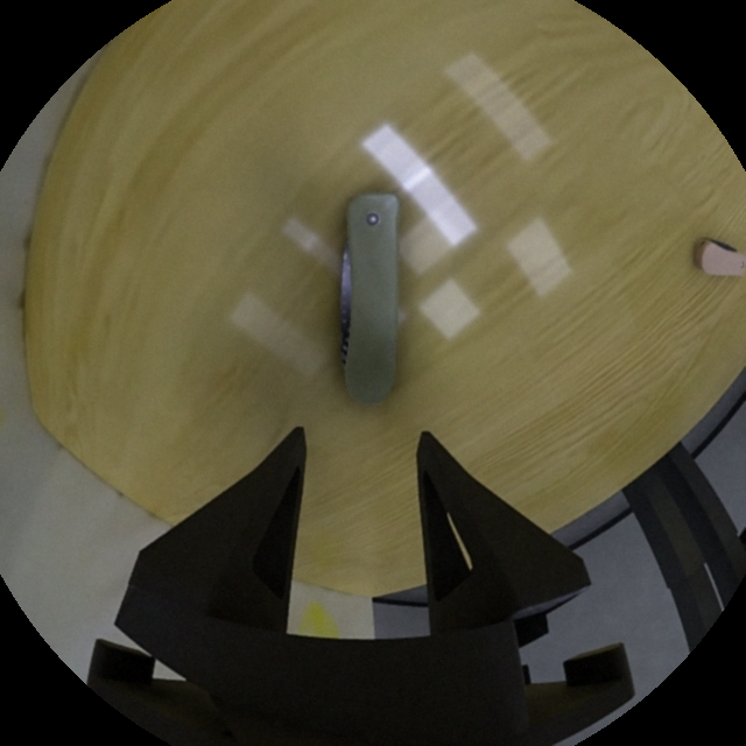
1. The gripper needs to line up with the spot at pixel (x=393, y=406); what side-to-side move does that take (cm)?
Right: 1.6 centimeters.
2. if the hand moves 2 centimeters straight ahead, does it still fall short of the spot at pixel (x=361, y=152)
Yes.
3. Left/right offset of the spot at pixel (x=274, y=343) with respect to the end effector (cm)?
Left: 4.5 centimeters.
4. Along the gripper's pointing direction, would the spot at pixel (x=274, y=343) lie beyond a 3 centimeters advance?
Yes.
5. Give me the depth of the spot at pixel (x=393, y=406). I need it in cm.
~16.4 centimeters.
